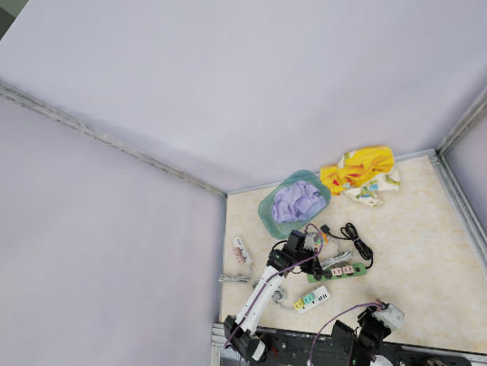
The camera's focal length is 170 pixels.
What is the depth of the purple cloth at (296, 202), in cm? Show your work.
Actual size ≈ 28.3 cm
Opposite edges: (275, 221), (315, 186)
Apparent size = √((315 - 275)² + (221 - 186)²) = 53 px
Distance from the camera = focal length × actual size / apparent size = 170 × 28.3 / 53 = 90.8 cm
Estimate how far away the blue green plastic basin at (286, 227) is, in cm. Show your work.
Actual size ≈ 37.4 cm
Opposite edges: (265, 227), (321, 181)
Apparent size = √((321 - 265)² + (227 - 181)²) = 72 px
Distance from the camera = focal length × actual size / apparent size = 170 × 37.4 / 72 = 88.3 cm
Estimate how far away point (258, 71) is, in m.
0.459
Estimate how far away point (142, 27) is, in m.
0.365
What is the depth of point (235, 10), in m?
0.346
